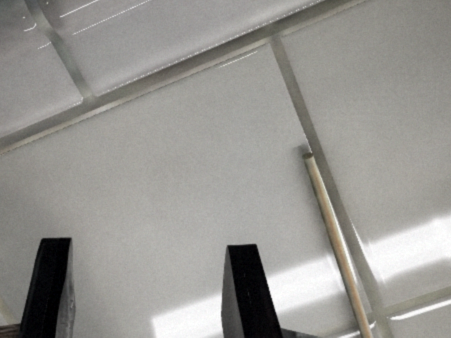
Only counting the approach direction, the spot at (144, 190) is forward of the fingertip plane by 4.2 cm.
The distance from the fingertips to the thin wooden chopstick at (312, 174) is 6.0 cm.
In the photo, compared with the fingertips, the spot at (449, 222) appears higher.
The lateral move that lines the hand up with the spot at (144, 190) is 0.1 cm left.
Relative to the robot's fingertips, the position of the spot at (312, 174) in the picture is higher.
